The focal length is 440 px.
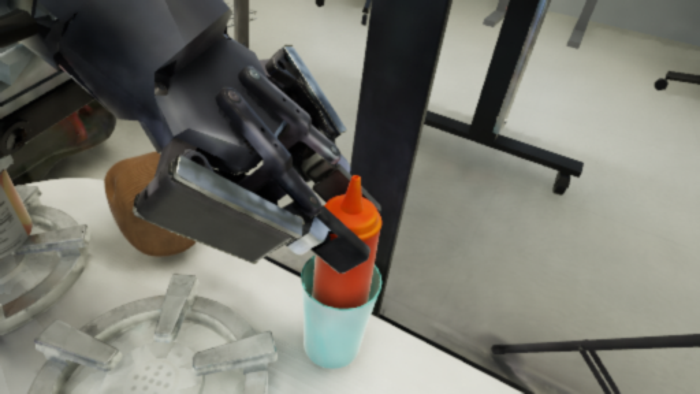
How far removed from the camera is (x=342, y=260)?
0.739 ft

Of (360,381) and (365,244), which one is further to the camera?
(360,381)

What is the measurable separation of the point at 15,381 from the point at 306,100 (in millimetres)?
238

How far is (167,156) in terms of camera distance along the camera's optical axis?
0.552 feet

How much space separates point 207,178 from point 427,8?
342mm

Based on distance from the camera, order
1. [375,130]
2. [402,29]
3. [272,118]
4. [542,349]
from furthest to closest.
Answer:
[542,349] → [375,130] → [402,29] → [272,118]

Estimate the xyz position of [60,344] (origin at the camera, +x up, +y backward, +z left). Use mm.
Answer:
(-85, -254, 167)

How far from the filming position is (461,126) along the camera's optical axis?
1.385 m

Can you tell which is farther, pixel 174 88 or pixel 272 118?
pixel 272 118

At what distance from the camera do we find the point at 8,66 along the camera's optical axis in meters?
0.186

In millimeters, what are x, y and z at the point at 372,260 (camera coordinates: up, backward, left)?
(-35, -243, -12)

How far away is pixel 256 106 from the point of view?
0.213 m

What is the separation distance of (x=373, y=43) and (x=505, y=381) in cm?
55.6

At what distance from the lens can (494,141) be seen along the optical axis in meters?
1.331

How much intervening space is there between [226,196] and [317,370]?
169 mm

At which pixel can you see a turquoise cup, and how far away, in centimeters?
(332, 326), 25.5 centimeters

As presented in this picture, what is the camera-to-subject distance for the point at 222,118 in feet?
0.622

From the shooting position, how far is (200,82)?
190 mm
